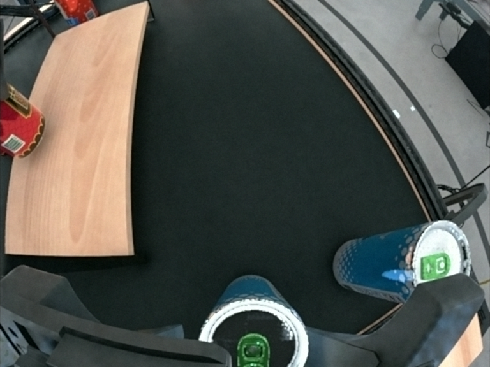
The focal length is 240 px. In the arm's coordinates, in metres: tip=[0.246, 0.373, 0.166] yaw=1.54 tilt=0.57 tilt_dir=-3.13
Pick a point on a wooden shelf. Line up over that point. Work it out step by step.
Wooden shelf: at (61, 224)
Going straight down, the gripper lands at: (243, 307)
Error right in the picture: about -0.190 m
Error up in the picture: about 0.067 m
Picture right, in the arm's axes = (cos(yaw), sin(yaw)) = (cos(1.54), sin(1.54)) = (0.031, 1.000)
Picture up, in the arm's axes = (-sin(yaw), cos(yaw)) = (-1.000, 0.031)
Move = error right * picture right + error up * picture up = -0.190 * (0.031, 1.000) + 0.067 * (-1.000, 0.031) = (-0.073, -0.188) m
New position = tip + move = (0.246, 0.373) + (-0.073, -0.188) = (0.173, 0.185) m
Length of the move = sqrt((-0.073)^2 + (-0.188)^2) = 0.202 m
Already lined up (within 0.02 m)? 0.202 >= 0.02, so no
